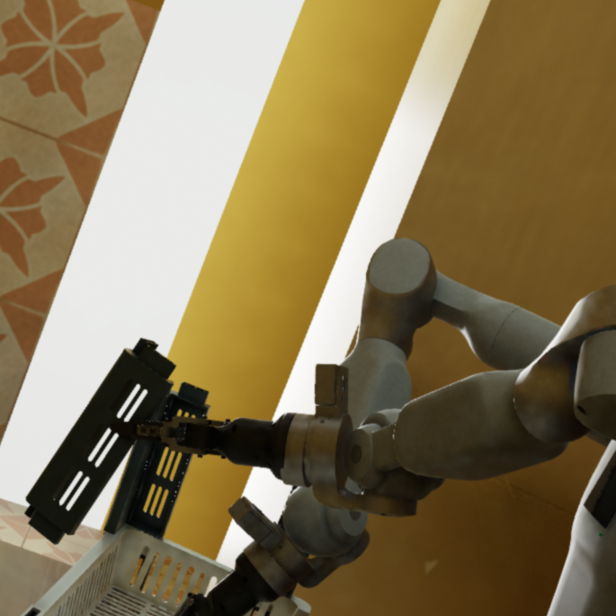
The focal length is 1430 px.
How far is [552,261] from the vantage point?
7.813 ft

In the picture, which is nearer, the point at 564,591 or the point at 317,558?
the point at 564,591

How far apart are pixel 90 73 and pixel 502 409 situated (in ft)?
4.758

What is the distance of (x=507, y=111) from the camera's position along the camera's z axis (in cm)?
233.2

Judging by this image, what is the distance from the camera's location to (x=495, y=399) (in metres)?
1.236

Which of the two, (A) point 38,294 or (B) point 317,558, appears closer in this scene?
(B) point 317,558

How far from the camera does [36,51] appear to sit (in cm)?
246.6

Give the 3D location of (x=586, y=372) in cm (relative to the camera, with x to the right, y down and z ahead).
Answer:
(21.7, 5.0, 111.8)

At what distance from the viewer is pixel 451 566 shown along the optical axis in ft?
8.128

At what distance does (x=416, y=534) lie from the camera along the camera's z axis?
8.086 ft

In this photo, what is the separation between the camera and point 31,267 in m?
2.540

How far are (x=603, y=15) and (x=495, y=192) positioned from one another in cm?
33.2

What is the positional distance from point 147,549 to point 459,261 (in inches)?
29.79

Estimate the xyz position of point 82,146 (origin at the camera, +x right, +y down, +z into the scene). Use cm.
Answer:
(-39.8, -28.6, 250.2)

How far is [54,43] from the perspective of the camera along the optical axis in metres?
2.465

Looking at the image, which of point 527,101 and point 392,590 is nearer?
point 527,101

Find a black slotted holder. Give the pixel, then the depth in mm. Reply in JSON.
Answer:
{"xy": [136, 468], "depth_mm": 1877}

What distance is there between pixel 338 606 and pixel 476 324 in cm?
82.3
